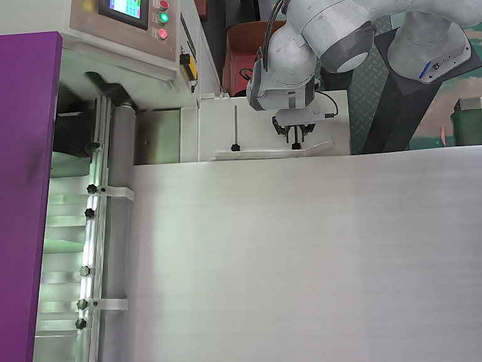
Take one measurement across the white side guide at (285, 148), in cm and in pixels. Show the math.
True size ≈ 37.5 cm
Edges: (212, 152), (328, 147)
Size in the image = √((328 − 212)² + (152 − 147)²) = 116 px
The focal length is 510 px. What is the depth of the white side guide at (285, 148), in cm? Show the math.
Distance from the camera = focal length × true size / size in the image = 510 × 37.5 / 116 = 164.9 cm
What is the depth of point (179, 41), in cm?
153.9
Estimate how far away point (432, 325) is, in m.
1.44
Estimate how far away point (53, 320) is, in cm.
158.5
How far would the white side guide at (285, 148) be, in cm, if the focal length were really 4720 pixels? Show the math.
Distance from the camera = focal length × true size / size in the image = 4720 × 37.5 / 116 = 1525.9 cm
